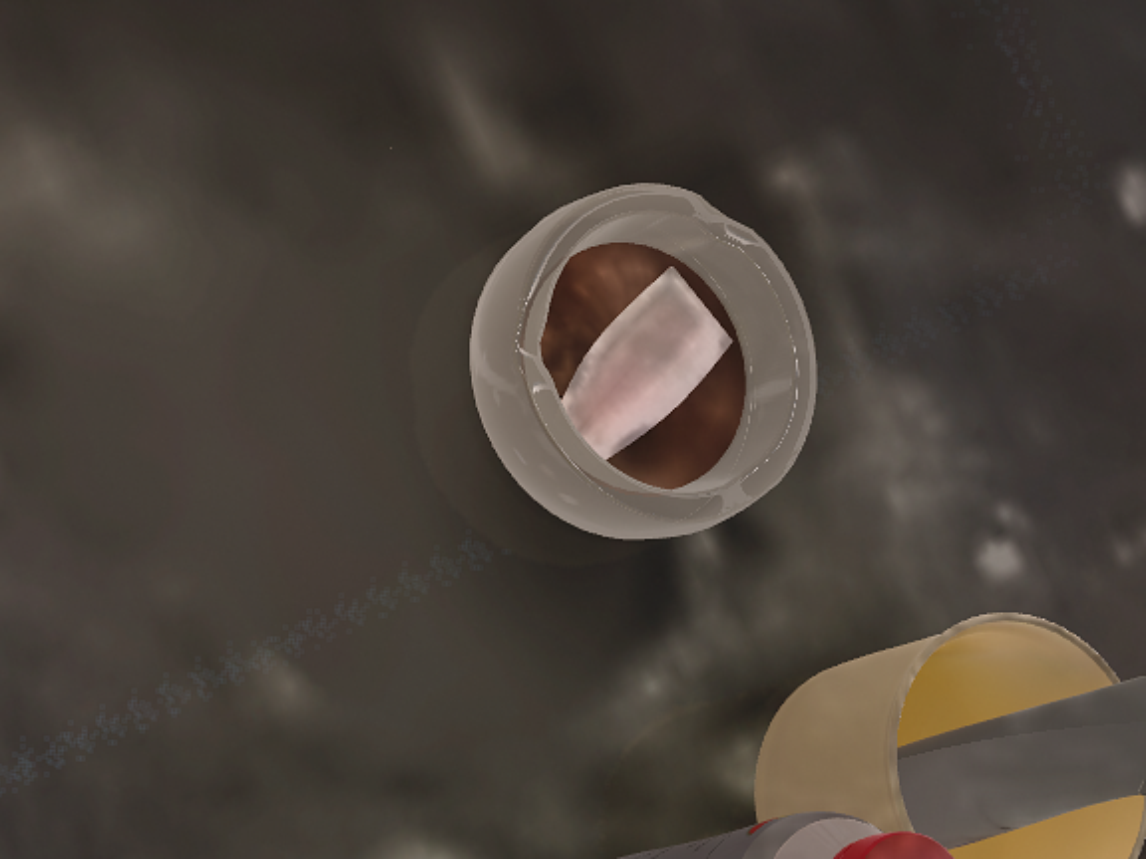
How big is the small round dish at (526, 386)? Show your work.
Actual span ≈ 10.4 cm
Edges: (564, 207), (721, 520)
Apparent span = √((721 − 564)² + (520 − 207)²) = 350 px
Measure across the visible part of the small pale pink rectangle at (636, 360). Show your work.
Actual span ≈ 3.2 cm
Edges: (606, 330), (679, 403)
Apparent span = √((679 − 606)² + (403 − 330)²) = 103 px
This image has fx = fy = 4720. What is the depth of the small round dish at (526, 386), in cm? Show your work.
Depth = focal length × actual span / apparent span = 4720 × 10.4 / 350 = 140.3 cm
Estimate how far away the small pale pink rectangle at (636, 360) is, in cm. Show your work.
Depth = focal length × actual span / apparent span = 4720 × 3.2 / 103 = 146.6 cm
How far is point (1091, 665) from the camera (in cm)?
139.8
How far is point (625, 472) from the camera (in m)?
1.414
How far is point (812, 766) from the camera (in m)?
1.395
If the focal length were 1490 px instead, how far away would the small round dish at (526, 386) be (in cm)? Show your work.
Depth = focal length × actual span / apparent span = 1490 × 10.4 / 350 = 44.3 cm
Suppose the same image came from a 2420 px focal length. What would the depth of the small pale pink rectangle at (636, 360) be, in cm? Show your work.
Depth = focal length × actual span / apparent span = 2420 × 3.2 / 103 = 75.2 cm
